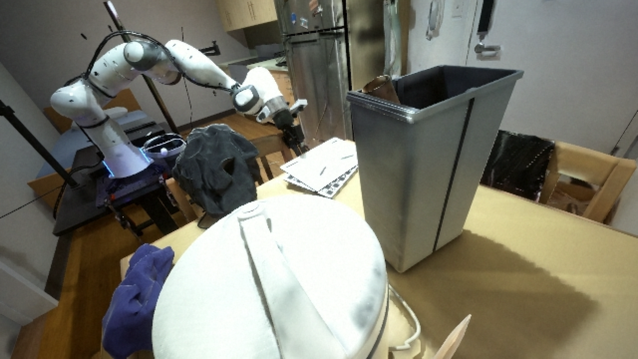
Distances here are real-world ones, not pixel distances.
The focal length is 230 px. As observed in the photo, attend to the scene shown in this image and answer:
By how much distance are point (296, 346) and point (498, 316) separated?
1.340 ft

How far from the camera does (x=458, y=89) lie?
1.428ft

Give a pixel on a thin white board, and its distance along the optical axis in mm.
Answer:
(304, 168), 841 mm

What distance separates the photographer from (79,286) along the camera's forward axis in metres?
1.593

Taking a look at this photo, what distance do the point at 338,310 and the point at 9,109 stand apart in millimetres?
1527

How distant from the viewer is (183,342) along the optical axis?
0.707 feet

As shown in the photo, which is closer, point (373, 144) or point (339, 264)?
point (339, 264)

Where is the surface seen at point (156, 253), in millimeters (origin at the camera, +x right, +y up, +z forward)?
(-384, -175, 550)

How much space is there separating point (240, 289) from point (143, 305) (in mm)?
289

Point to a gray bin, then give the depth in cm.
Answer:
(399, 158), 33.4 cm

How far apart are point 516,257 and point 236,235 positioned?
554mm

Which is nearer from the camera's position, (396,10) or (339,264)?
(339,264)

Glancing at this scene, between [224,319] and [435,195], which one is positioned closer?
[224,319]

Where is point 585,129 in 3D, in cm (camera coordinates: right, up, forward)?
(166.5, 31.4, 145.7)

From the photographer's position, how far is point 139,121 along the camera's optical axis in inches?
64.41

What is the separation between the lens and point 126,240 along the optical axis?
191.5cm

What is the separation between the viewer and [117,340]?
15.26 inches

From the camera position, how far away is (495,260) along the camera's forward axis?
48.5 centimetres

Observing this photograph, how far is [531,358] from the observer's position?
35.0cm

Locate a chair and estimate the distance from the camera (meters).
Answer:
[583,159], 0.577 meters

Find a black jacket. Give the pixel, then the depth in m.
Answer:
(229, 158), 0.754 m
